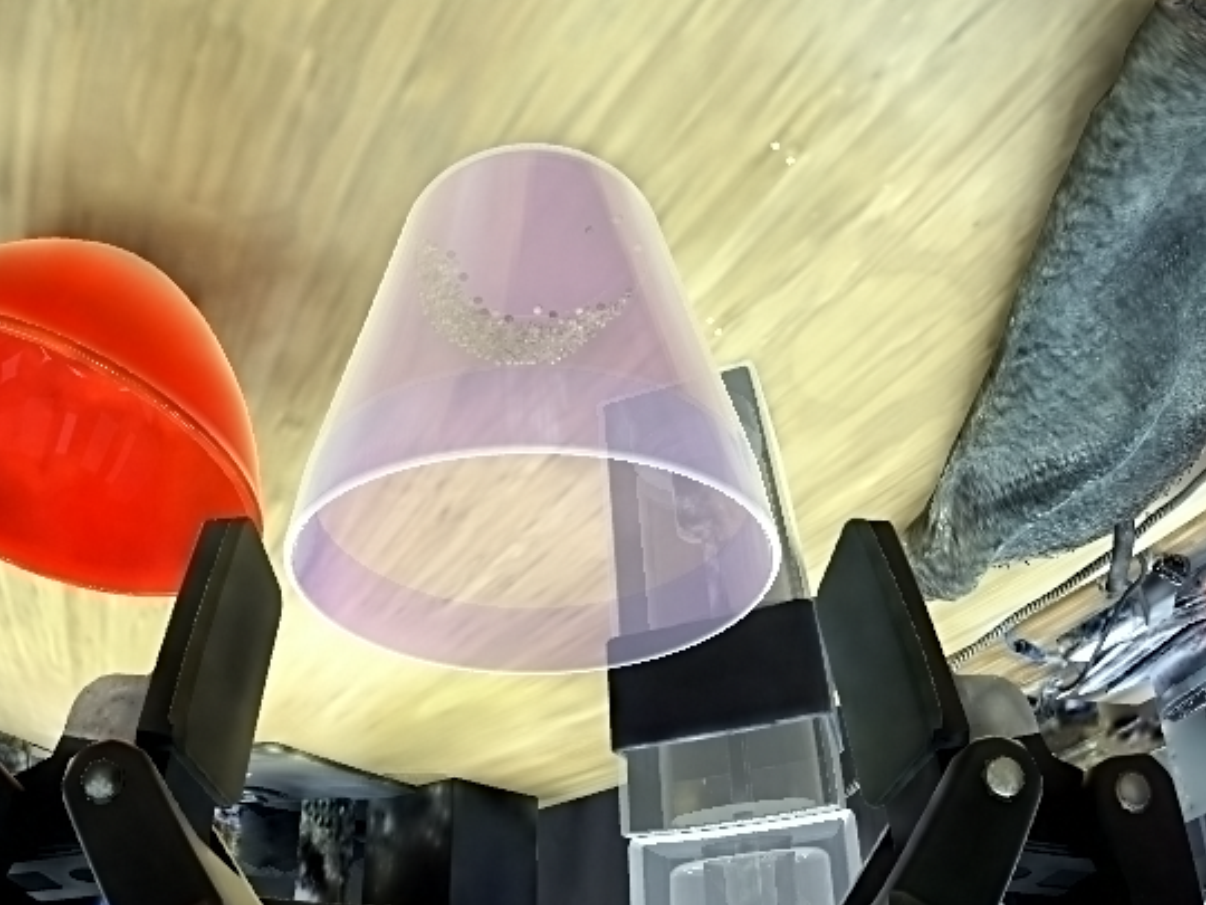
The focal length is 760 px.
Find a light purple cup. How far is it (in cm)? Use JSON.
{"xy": [530, 398], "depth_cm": 8.9}
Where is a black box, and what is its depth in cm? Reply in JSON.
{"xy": [467, 863], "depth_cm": 55.3}
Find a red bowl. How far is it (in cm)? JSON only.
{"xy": [90, 356], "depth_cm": 11.3}
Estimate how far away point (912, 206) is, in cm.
15.4
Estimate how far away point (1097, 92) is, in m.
0.125
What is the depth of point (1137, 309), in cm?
15.2
